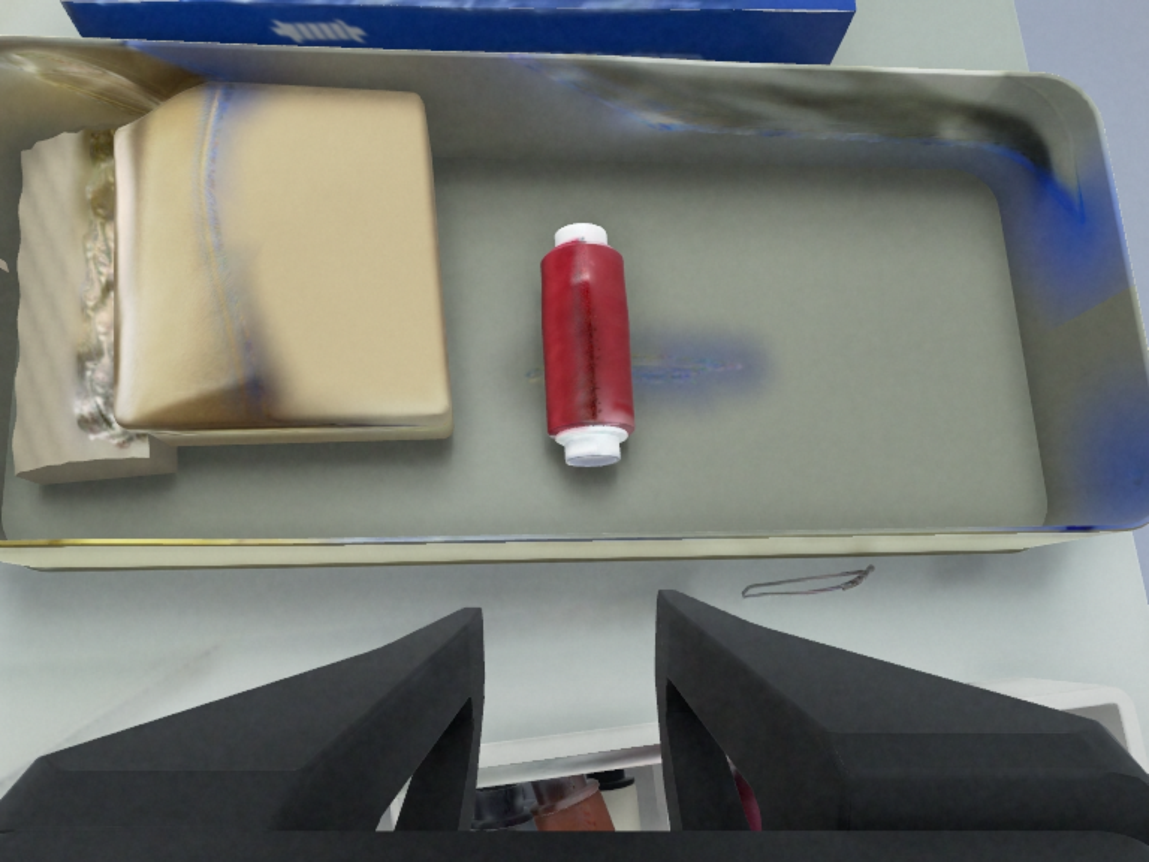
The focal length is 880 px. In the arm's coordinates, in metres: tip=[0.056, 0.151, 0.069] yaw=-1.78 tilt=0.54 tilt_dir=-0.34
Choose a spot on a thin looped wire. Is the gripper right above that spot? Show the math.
Thin looped wire: pixel (863, 575)
Spot straight below the gripper: (542, 637)
Error right in the image: about 0.080 m
Error up in the image: about 0.015 m
Image right, in the arm's axes = (cos(yaw), sin(yaw)) = (cos(-1.78), sin(-1.78)) = (-0.208, -0.978)
Image up, in the arm's axes = (-sin(yaw), cos(yaw)) = (0.978, -0.208)
Move = error right * image right + error up * image up = 0.080 * (-0.208, -0.978) + 0.015 * (0.978, -0.208) = (-0.002, -0.081) m
New position = tip + move = (0.056, 0.151) + (-0.002, -0.081) = (0.054, 0.070) m
Length of the move = sqrt((-0.002)^2 + (-0.081)^2) = 0.081 m
Lined up (within 0.02 m)? 0.081 >= 0.02, so no
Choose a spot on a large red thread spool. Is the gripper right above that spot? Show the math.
Large red thread spool: pixel (596, 289)
Spot straight below the gripper: (542, 637)
Error right in the image: about 0.011 m
Error up in the image: about 0.080 m
Image right, in the arm's axes = (cos(yaw), sin(yaw)) = (cos(-1.78), sin(-1.78)) = (-0.208, -0.978)
Image up, in the arm's axes = (-sin(yaw), cos(yaw)) = (0.978, -0.208)
Move = error right * image right + error up * image up = 0.011 * (-0.208, -0.978) + 0.080 * (0.978, -0.208) = (0.076, -0.027) m
New position = tip + move = (0.056, 0.151) + (0.076, -0.027) = (0.132, 0.124) m
Length of the move = sqrt(0.076^2 + (-0.027)^2) = 0.081 m
Lined up (within 0.02 m)? 0.081 >= 0.02, so no
